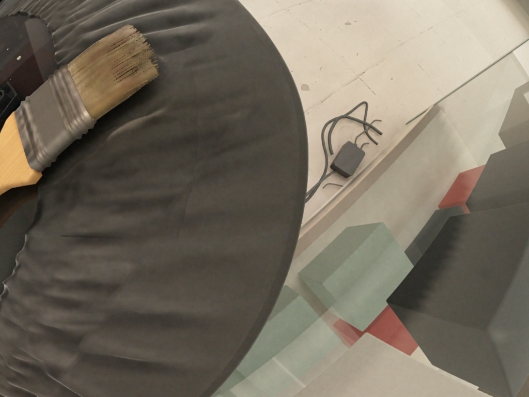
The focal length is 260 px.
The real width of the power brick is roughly 2.2 in.
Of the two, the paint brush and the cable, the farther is the cable.
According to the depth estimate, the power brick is 22.4 in from the camera.
